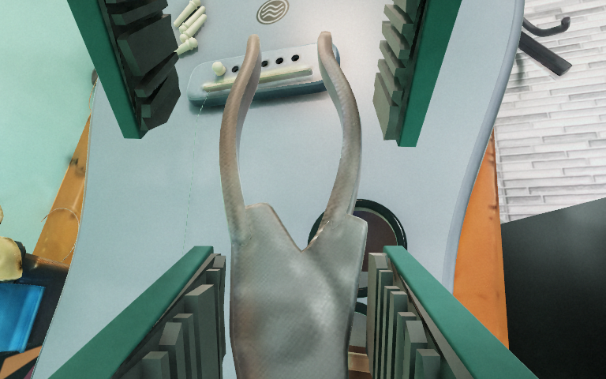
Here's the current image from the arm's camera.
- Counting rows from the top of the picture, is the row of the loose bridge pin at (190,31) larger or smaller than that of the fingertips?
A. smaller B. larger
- A.
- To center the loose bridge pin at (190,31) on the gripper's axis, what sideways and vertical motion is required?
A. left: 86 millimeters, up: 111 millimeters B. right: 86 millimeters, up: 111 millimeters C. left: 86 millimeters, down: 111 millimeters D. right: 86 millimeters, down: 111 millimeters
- A.
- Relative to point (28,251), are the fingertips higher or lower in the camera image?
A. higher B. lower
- B.
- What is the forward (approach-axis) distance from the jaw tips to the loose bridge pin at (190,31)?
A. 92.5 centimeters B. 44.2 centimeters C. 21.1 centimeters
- C.
